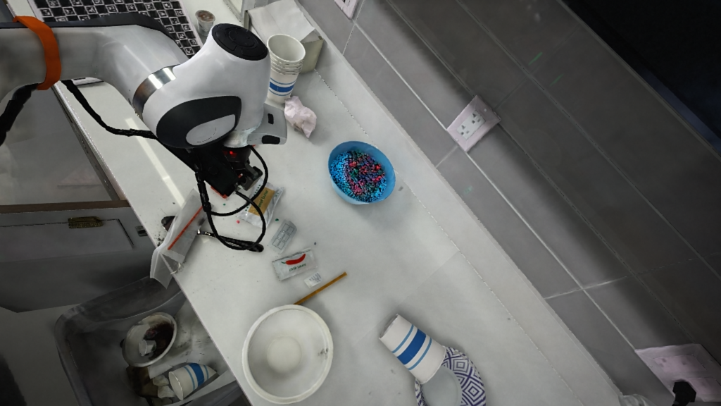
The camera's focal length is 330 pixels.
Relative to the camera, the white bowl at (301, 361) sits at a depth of 62.3 cm.
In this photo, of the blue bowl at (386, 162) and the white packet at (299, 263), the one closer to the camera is the white packet.
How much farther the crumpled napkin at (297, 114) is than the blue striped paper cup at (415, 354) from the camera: 17.6 cm.
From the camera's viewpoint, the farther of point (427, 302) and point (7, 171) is point (7, 171).
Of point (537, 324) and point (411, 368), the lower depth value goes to point (411, 368).
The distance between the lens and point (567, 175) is 61.7 cm.
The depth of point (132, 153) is 68.6 cm.
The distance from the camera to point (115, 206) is 66.8 cm.
